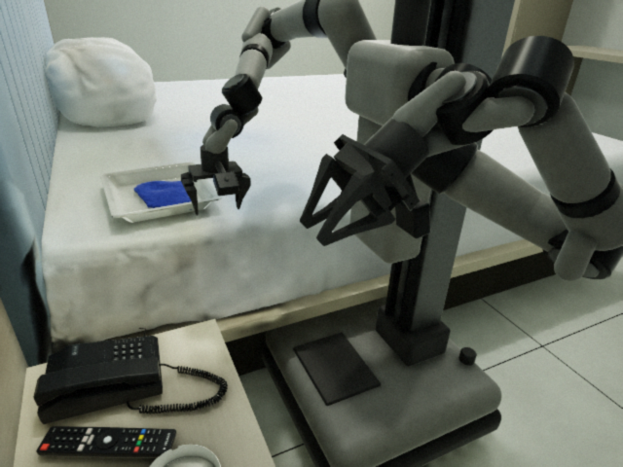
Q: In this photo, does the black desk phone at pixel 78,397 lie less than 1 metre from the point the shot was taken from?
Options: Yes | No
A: Yes
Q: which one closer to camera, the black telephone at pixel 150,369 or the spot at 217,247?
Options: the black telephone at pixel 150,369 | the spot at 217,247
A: the black telephone at pixel 150,369
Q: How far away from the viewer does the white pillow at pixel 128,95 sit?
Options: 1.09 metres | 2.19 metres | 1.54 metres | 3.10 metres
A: 1.54 metres
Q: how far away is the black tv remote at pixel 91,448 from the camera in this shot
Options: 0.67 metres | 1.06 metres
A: 0.67 metres
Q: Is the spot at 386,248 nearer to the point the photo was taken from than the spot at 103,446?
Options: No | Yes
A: No
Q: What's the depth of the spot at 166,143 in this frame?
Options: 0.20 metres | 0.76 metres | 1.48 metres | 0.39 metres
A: 1.48 metres
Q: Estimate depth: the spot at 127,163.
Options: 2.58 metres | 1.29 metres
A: 1.29 metres
